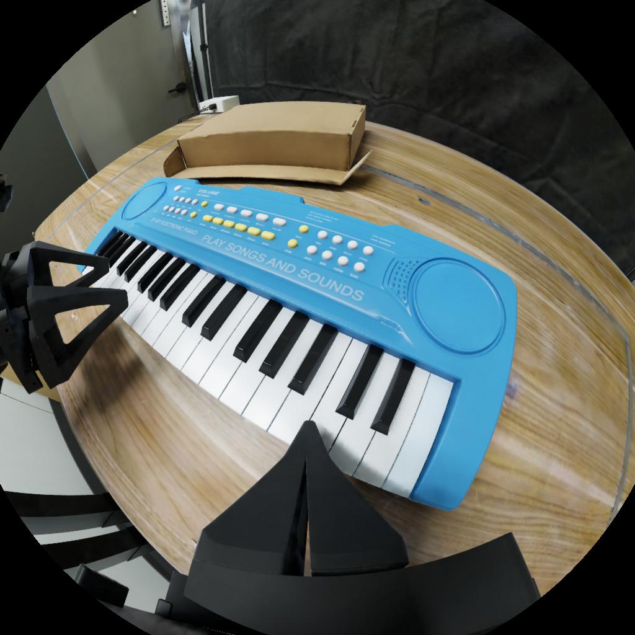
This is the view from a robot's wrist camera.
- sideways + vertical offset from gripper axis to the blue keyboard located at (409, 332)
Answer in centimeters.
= 5.4 to the right, 3.5 up
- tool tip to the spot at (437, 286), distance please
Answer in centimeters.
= 10.9
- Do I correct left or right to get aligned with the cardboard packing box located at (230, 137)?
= left
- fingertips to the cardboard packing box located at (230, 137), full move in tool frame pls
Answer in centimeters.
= 12.0 to the left, 23.5 up, 26.3 forward
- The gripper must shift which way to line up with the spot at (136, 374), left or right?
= left
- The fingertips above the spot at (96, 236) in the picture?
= no
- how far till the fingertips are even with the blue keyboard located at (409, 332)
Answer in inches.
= 1.3
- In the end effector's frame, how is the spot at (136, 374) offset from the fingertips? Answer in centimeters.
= 14.6 to the left, 1.3 down, 5.2 forward
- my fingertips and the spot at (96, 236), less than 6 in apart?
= no
